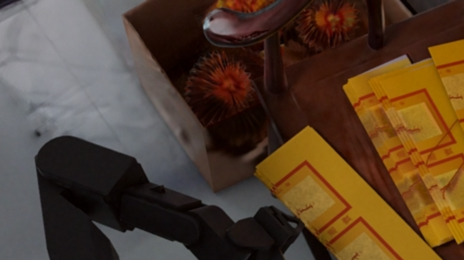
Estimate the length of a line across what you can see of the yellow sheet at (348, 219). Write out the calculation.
True size ≈ 11.9 cm
Edge pixels: (327, 240), (376, 193)
Apparent size = sqrt((376 - 327)^2 + (240 - 193)^2) = 68 px
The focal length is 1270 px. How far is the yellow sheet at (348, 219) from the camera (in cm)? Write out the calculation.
Distance from the camera = focal length * true size / apparent size = 1270 * 11.9 / 68 = 222.2 cm
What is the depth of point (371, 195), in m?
2.12
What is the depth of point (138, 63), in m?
2.62
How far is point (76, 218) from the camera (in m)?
1.91
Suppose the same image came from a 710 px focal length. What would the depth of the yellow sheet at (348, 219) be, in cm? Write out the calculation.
Distance from the camera = focal length * true size / apparent size = 710 * 11.9 / 68 = 124.2 cm
